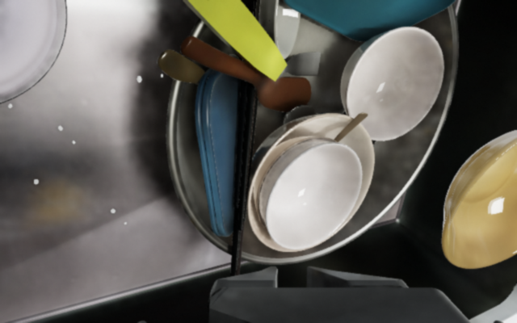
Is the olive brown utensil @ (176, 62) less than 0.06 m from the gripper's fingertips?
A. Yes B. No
B
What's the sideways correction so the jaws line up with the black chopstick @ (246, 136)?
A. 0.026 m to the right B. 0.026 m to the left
B
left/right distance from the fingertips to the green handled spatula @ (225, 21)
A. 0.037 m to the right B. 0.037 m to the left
B
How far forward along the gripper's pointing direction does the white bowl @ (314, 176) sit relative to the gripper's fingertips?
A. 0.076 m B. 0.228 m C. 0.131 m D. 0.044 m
B
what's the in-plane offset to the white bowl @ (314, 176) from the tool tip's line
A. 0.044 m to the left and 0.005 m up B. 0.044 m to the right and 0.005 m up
B
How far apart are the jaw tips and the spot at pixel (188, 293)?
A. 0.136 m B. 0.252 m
B
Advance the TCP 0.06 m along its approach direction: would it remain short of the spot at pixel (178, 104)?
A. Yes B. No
A
